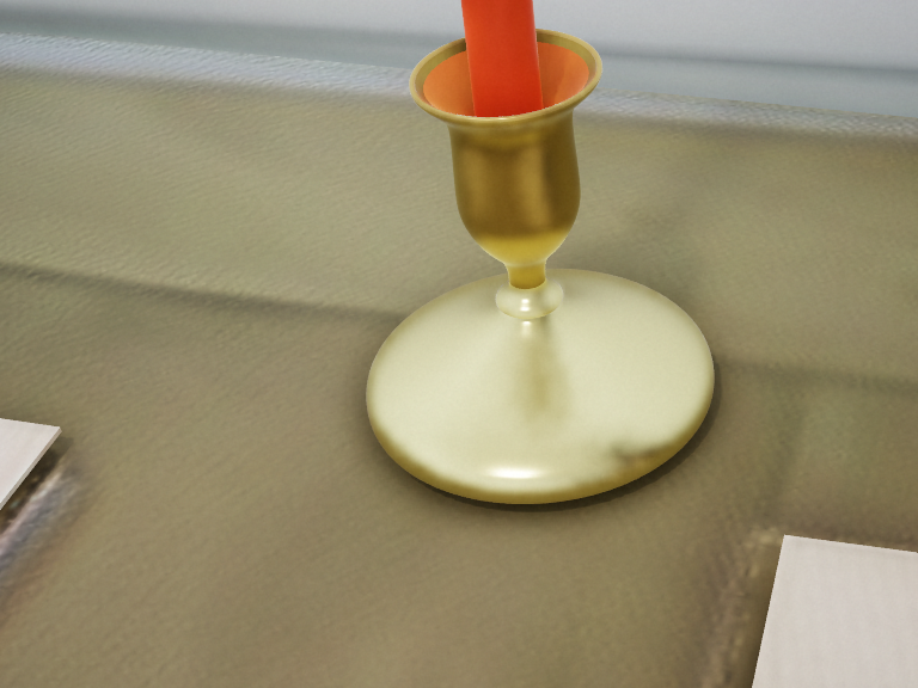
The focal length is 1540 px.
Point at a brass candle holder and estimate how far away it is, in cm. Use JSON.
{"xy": [483, 351], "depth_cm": 30.0}
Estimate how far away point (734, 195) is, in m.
0.370
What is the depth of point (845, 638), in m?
0.251
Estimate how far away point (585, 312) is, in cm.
30.5
